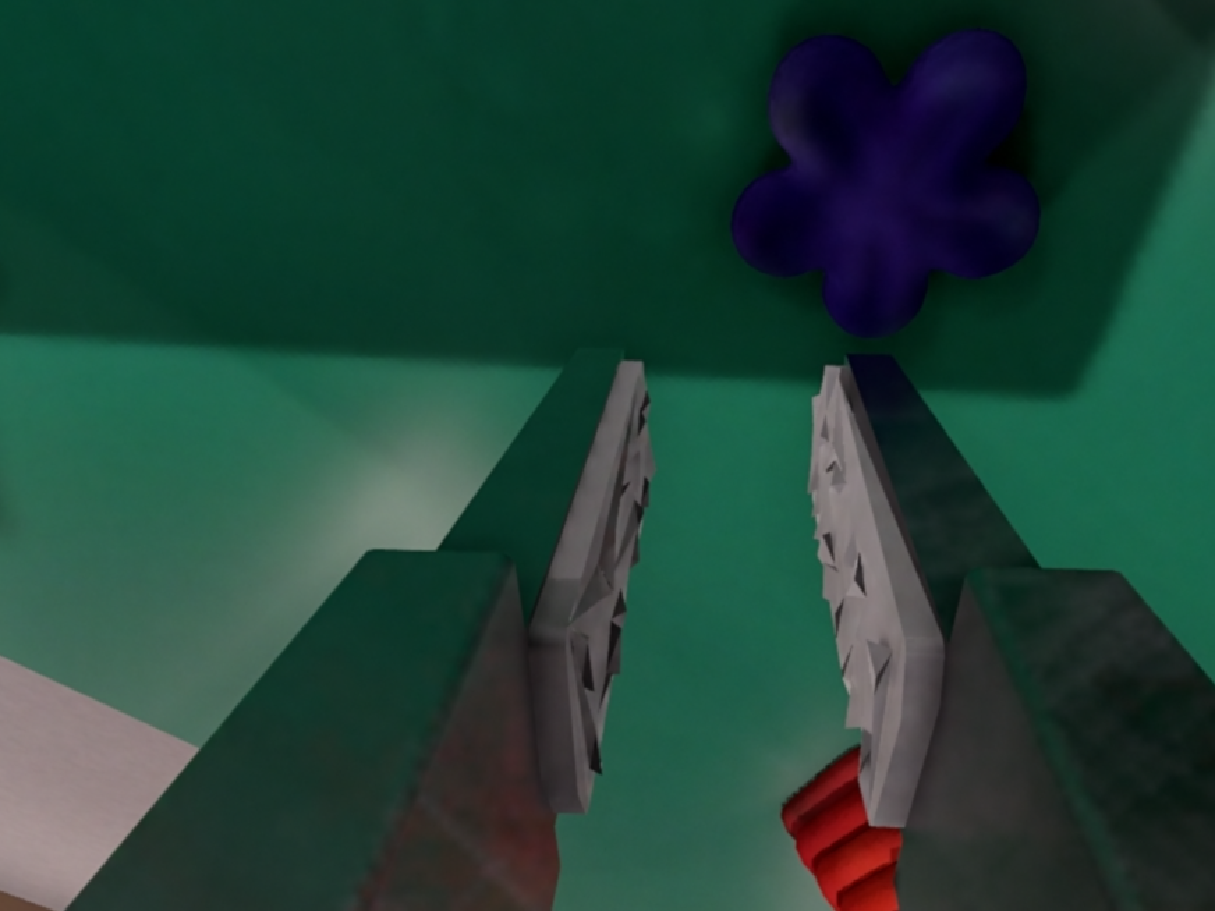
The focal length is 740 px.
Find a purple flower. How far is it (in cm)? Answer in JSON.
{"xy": [913, 213], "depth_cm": 7.8}
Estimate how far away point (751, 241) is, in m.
0.082
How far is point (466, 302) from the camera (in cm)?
9.9
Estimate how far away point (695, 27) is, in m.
0.076
